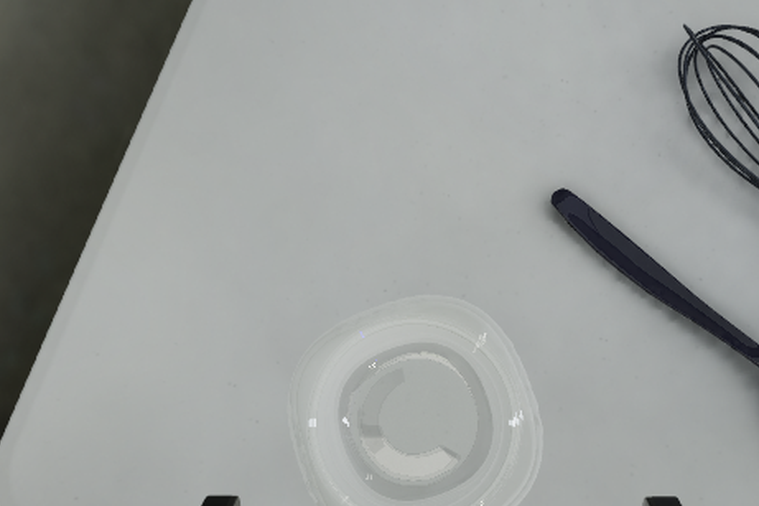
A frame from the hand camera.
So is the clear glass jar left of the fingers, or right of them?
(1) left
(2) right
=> 1
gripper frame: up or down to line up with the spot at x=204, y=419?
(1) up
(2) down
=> 2
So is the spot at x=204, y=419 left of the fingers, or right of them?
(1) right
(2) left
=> 2
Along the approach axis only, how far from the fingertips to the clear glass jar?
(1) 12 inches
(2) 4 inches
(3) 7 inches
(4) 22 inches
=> 3
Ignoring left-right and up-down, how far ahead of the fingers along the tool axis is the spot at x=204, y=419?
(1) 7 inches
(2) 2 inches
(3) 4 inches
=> 1
